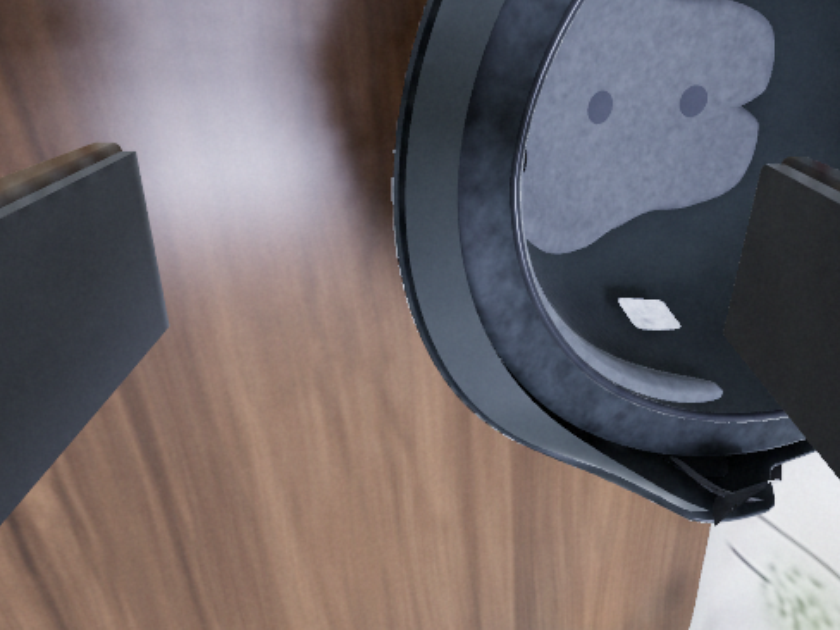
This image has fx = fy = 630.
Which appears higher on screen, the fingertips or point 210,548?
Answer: the fingertips
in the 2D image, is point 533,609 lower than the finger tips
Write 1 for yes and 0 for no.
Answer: 1
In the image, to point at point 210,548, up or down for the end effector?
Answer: down
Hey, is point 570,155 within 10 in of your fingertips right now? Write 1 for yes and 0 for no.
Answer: 1
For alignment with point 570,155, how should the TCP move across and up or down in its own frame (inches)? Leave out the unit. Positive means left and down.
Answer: -1.8, 0.9
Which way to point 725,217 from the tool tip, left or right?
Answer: right
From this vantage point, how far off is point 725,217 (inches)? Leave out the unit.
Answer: 11.0
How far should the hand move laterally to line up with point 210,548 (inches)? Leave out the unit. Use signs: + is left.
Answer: 4.5
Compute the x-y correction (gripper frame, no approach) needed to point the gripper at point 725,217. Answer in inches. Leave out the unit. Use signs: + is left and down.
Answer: -4.8, 2.2
